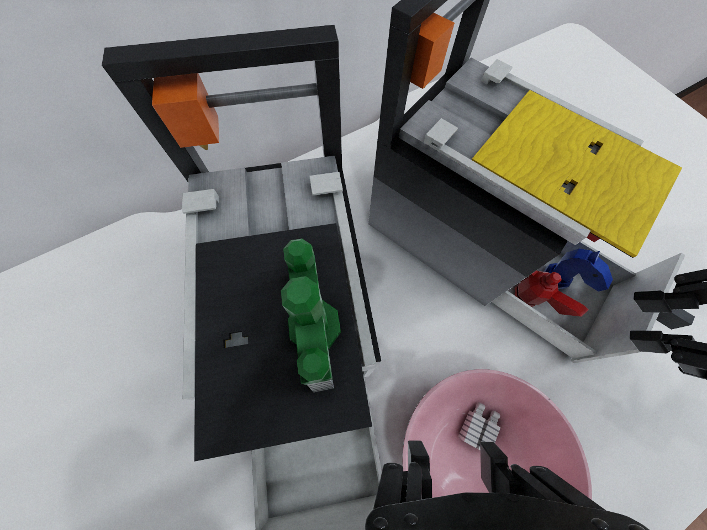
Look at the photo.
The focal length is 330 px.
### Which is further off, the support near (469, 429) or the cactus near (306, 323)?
The support

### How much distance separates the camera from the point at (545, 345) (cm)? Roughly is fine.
37 cm

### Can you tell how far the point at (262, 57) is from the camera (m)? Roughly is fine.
0.18 m

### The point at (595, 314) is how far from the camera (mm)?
373 mm

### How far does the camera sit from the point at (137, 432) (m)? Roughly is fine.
0.33 m

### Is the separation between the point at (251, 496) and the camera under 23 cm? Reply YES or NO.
NO

